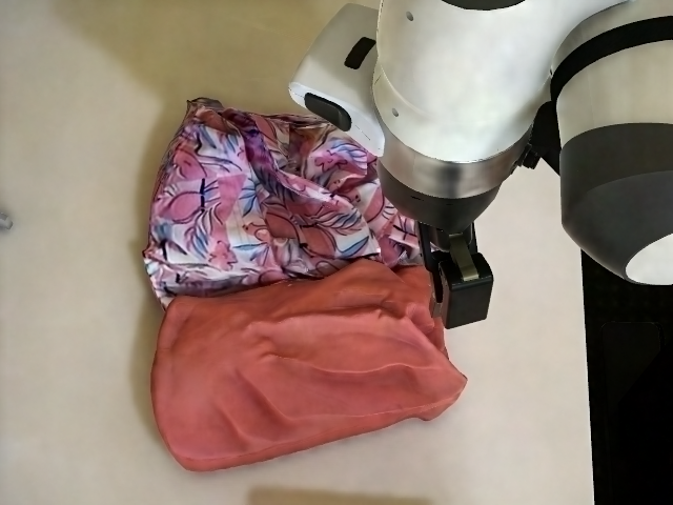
distance from camera to the plain coral red cloth @ [383, 357]? A rough figure will do. Tell me briefly.

Looks like 1.01 meters.

distance from camera to the point at [280, 446]? A rough figure will do. Tell me briefly.

Looks like 1.02 meters.

distance from camera to the point at [75, 237]? A rough figure will do. Tell me briefly.

Looks like 1.13 meters.

distance from camera to the point at [236, 432]? A rough figure will do. Tell me briefly.

Looks like 1.01 meters.

distance from camera to the point at [659, 378]? A rough figure will do. Tell me briefly.

Looks like 1.71 meters.

distance from camera to the point at [123, 71]? A rough figure will do. Tell me briefly.

Looks like 1.20 meters.

